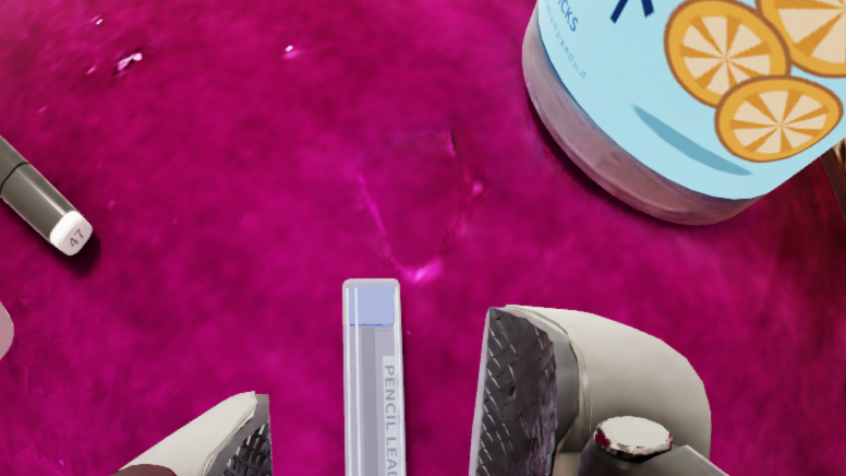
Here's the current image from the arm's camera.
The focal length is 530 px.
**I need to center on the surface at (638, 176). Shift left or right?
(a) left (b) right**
b

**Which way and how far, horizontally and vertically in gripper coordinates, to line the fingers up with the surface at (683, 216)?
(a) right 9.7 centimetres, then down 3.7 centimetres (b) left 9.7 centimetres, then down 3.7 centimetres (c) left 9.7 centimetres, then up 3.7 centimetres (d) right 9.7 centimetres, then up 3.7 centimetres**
d

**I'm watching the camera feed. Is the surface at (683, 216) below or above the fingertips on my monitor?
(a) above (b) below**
a

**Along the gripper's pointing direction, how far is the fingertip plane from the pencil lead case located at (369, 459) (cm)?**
2.1 centimetres

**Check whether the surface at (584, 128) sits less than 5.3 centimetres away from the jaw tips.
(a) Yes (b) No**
b

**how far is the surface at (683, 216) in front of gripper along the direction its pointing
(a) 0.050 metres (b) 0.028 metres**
a

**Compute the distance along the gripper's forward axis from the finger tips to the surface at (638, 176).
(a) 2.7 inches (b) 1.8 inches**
b

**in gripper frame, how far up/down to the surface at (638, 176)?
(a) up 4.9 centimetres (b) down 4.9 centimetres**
a

